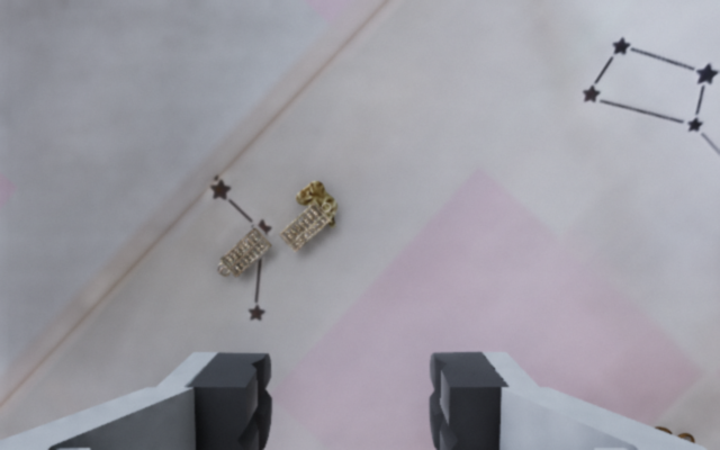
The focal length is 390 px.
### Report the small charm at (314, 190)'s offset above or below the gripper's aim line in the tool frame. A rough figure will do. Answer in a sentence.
In the end effector's frame, the small charm at (314, 190)'s up/down displacement from the approach line is 4 centimeters up.

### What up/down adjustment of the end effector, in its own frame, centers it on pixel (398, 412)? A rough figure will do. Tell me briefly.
Go 3 centimeters down.

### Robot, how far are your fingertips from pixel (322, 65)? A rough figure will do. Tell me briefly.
Pixel (322, 65) is located 9 centimeters from the end effector's fingertips.

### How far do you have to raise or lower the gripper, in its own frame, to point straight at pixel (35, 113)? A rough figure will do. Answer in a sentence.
Measured in the wrist cam image, pixel (35, 113)'s vertical distance from the end effector's aim line is 7 centimeters up.

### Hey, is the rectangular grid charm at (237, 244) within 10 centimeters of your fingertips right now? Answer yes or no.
Yes.

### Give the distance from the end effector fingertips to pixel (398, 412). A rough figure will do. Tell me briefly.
Right now, pixel (398, 412) is 6 centimeters from the gripper tips.

